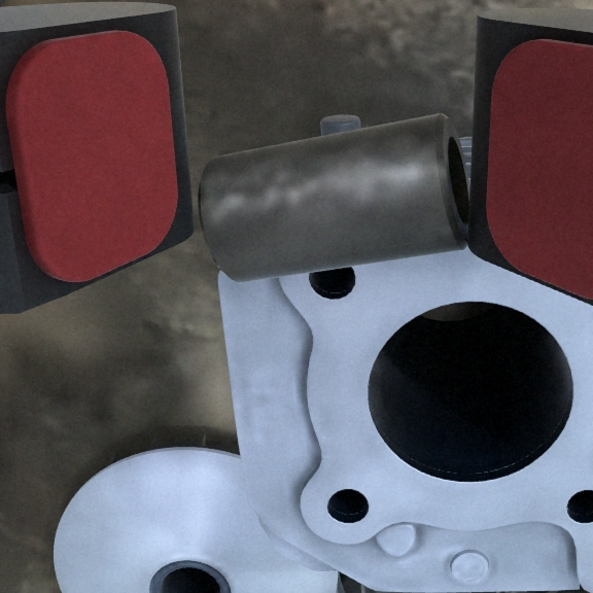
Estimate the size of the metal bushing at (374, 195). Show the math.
Real size ≈ 4.8 cm
Edges: (202, 229), (468, 178)
Apparent size = √((468 - 202)² + (229 - 178)²) = 271 px
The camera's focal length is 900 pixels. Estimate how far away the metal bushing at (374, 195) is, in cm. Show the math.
Depth = focal length · real size / apparent size = 900 · 4.8 / 271 = 15.9 cm
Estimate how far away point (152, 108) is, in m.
0.138
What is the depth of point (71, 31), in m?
0.125
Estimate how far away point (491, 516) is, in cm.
23.7
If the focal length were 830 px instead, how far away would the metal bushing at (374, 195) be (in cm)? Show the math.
Depth = focal length · real size / apparent size = 830 · 4.8 / 271 = 14.7 cm
